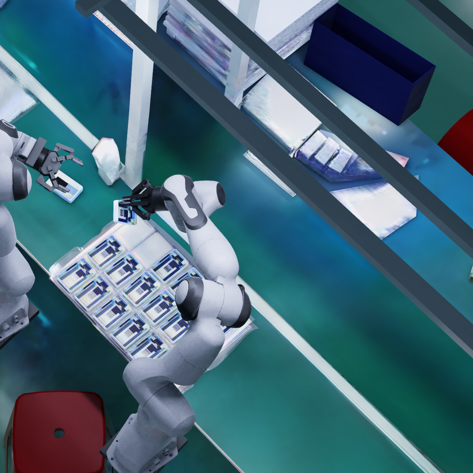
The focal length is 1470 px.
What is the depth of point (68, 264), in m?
4.623
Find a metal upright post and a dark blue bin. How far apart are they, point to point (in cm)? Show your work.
Metal upright post: pixel (137, 108), depth ≈ 436.9 cm
Dark blue bin: pixel (349, 41), depth ≈ 501.7 cm
Difference across the image ≈ 73.8 cm
Depth difference = 501.7 - 436.9 = 64.8 cm
Distance = √(difference across the image² + depth difference²) = √(73.8² + 64.8²) = 98.2 cm
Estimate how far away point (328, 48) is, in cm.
492.6
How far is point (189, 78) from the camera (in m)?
3.646
